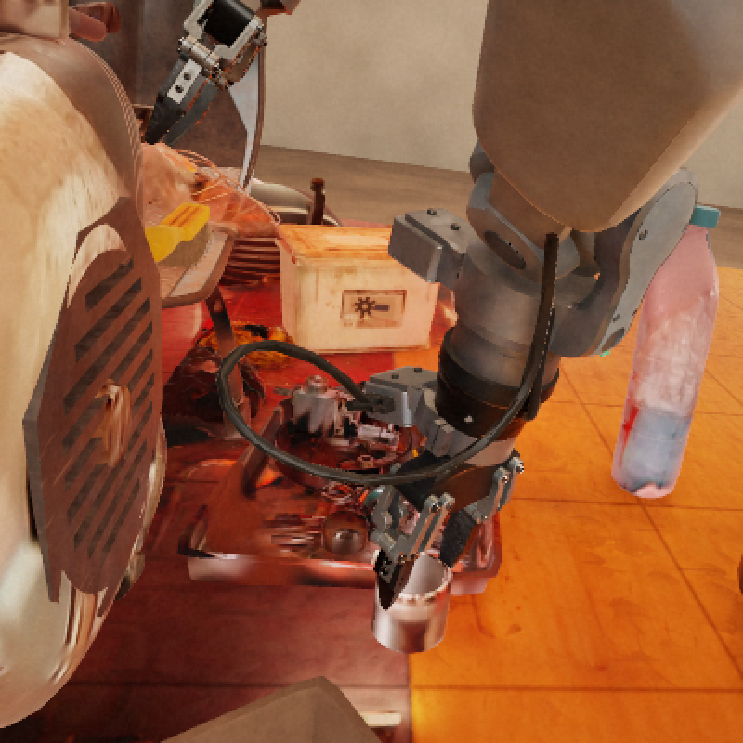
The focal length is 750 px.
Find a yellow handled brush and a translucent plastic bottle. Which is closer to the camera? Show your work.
Yellow handled brush: at (182, 238), depth ≈ 61.2 cm
Translucent plastic bottle: at (680, 292), depth ≈ 81.0 cm
Comparison: 61.2 < 81.0
Closer: yellow handled brush
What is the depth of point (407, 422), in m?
0.463
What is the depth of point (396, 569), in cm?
46.8
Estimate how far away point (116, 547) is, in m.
0.335
